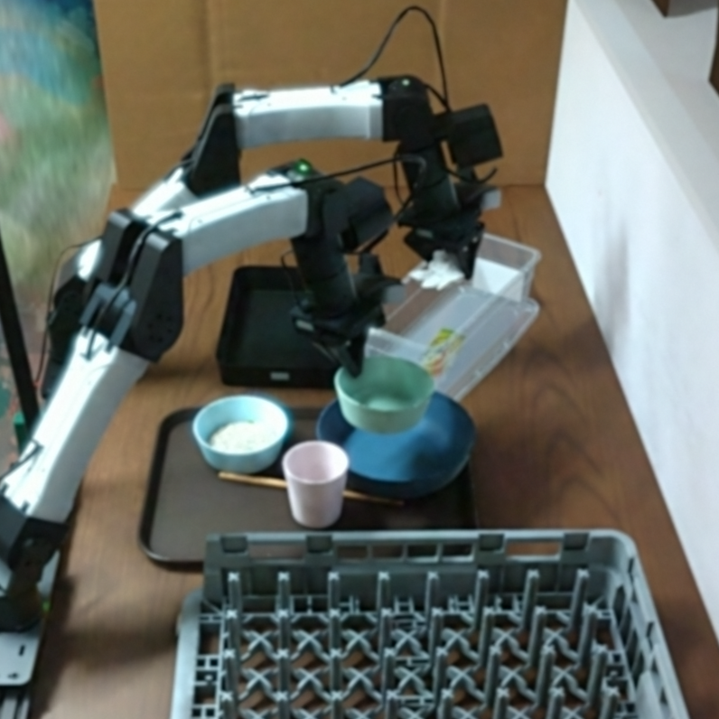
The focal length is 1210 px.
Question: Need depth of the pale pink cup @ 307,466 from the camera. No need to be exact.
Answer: I'd estimate 1.5 metres.

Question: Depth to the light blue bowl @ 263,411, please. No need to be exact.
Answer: Depth: 1.6 metres.

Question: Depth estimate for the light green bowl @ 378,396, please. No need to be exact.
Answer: Roughly 1.5 metres.

